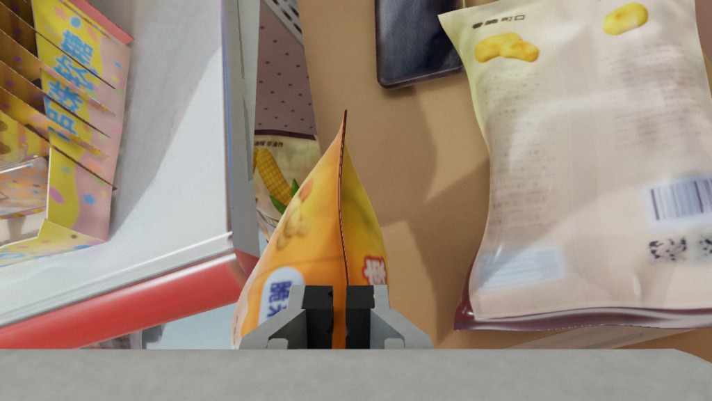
lateral correction for the snack box seen at (80, 38) = left
remaining stroke from the fingertips to the snack box seen at (80, 38) (mm) = 234
Cam view up-or-down from the gripper axis for the snack box seen at (80, 38) = up
